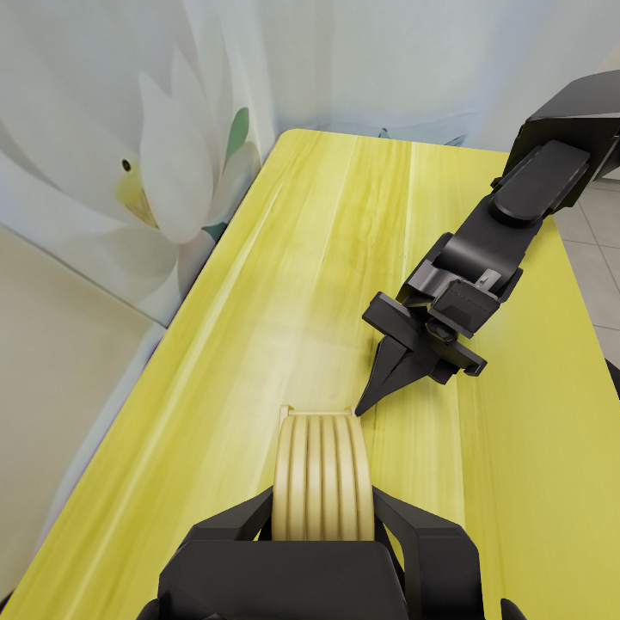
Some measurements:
[request] Tell me how far into the scene the tan wooden coaster at (333,501) sits, measured from the camera. In millimeters, please. Format: JSON
[reply] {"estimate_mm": 119}
[request] Tell me how far into the scene the pale wooden coaster at (343,446) sits, measured from the camera. In millimeters, please. Format: JSON
[reply] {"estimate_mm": 134}
[request] Tell me how far into the scene the spot at (386,339) sits, measured from the camera. In millimeters, please. Format: JSON
[reply] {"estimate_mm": 184}
[request] Tell me how far into the scene the spot at (343,566) sits, measured from the camera. In millimeters, please. Format: JSON
[reply] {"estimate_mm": 66}
[request] Tell me how far into the scene the spot at (463,321) sits, measured from the camera. In millimeters, please. Format: JSON
[reply] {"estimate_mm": 115}
[request] Tell me how far into the scene the spot at (282,517) sits, measured from the camera. In millimeters, please. Format: JSON
[reply] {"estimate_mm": 119}
